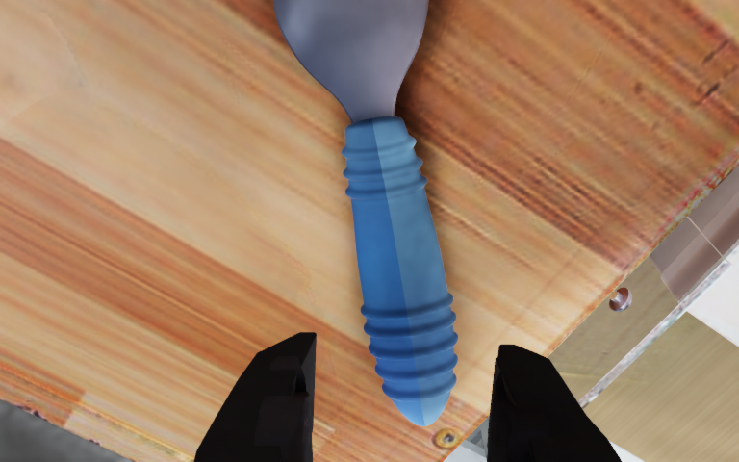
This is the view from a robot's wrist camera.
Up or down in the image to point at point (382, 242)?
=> up
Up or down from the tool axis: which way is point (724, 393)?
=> down
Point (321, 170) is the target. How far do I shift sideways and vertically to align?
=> left: 0.019 metres / up: 0.036 metres
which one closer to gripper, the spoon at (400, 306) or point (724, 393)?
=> the spoon
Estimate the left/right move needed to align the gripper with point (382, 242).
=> left: 0.003 metres
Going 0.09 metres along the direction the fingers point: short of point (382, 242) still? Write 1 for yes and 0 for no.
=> 0
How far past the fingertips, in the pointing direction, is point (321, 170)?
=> 0.046 metres
